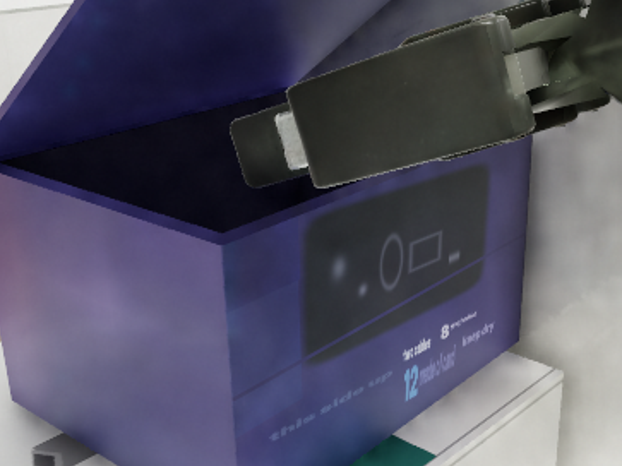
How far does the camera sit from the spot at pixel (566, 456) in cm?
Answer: Roughly 41 centimetres from the viewpoint.
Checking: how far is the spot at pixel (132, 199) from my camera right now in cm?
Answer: Roughly 39 centimetres.
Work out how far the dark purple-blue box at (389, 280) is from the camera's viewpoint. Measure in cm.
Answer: Estimated at 31 centimetres.
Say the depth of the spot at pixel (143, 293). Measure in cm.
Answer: It's about 28 centimetres away.
